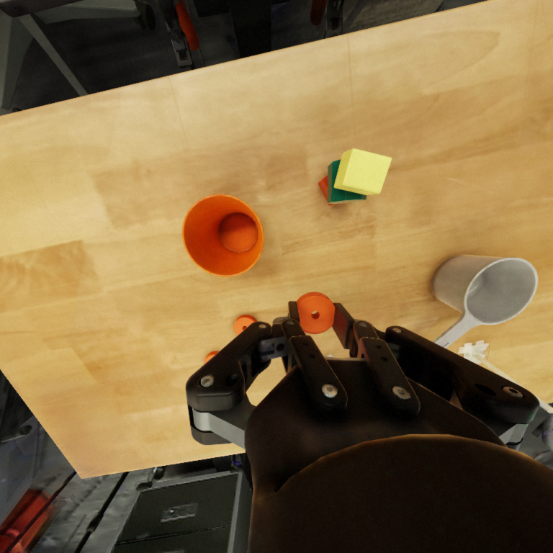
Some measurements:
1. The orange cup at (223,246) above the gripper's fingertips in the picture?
Yes.
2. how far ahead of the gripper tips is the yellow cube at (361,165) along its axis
Along the tool axis, the yellow cube at (361,165) sits beyond the tool tip by 0.017 m.
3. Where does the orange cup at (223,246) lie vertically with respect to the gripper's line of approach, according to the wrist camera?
In the tool frame, the up-or-down offset from the tool line to the orange cup at (223,246) is 0.048 m up.
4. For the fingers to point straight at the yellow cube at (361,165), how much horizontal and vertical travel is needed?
The sideways and vertical offset from the gripper's axis to the yellow cube at (361,165) is 0.035 m right and 0.122 m up.
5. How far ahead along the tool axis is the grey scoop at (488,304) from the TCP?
Along where the gripper points, the separation between its tips and the grey scoop at (488,304) is 0.092 m.
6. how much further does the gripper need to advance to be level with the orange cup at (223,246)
To be level with the orange cup at (223,246), the gripper must still advance 0.100 m.
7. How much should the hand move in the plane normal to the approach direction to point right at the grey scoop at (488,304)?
To center the grey scoop at (488,304) on the tool axis, the gripper moves 0.260 m right and 0.030 m down.
